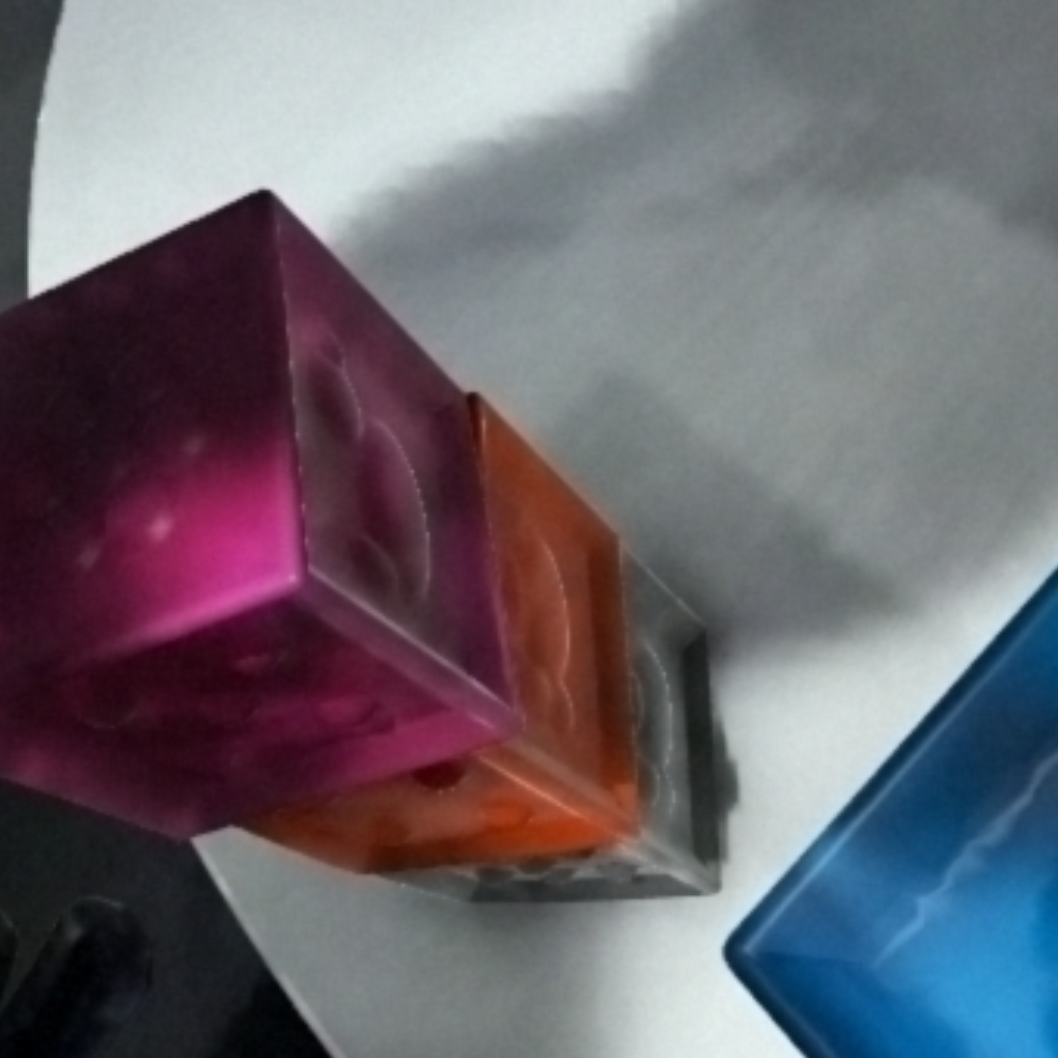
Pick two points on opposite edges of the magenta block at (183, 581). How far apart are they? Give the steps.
True size ≈ 7.5 cm
Endpoints: (90, 271), (255, 818)
Apparent size = √((255 - 90)² + (818 - 271)²) = 571 px
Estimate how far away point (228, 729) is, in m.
0.162
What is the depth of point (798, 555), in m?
0.276
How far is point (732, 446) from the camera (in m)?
0.296
